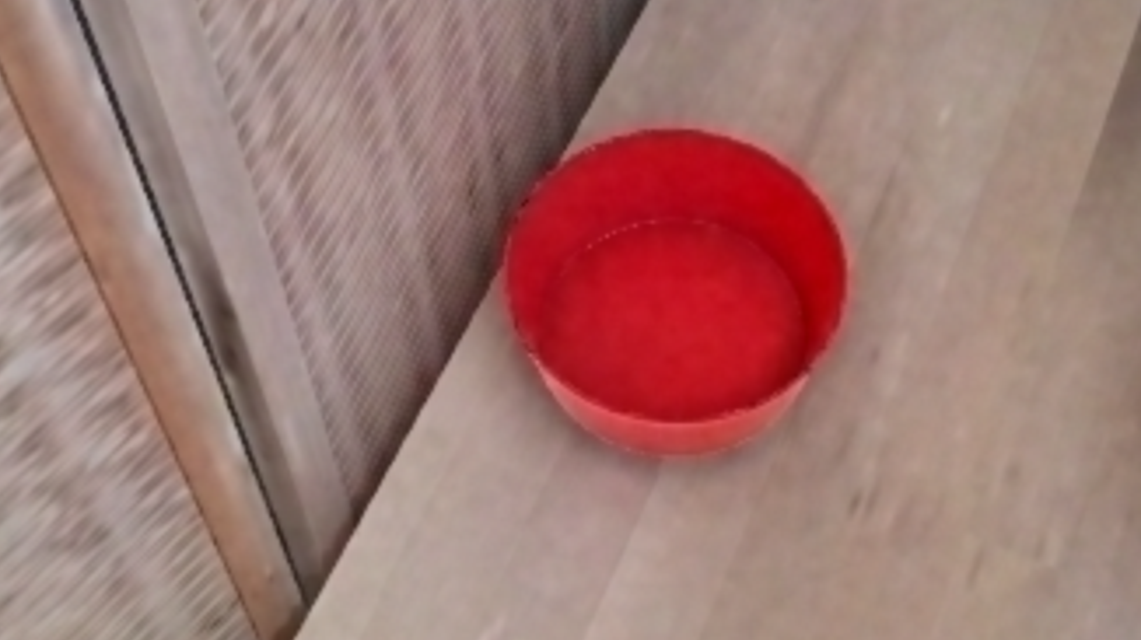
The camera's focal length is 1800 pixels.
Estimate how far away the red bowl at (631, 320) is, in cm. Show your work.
True size ≈ 11.9 cm
Edges: (556, 166), (792, 401)
Apparent size = sqrt((792 - 556)^2 + (401 - 166)^2) = 333 px
Depth = focal length * true size / apparent size = 1800 * 11.9 / 333 = 64.3 cm
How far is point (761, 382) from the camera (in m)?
0.63
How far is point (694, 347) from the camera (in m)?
0.64
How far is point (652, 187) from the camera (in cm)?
66.5
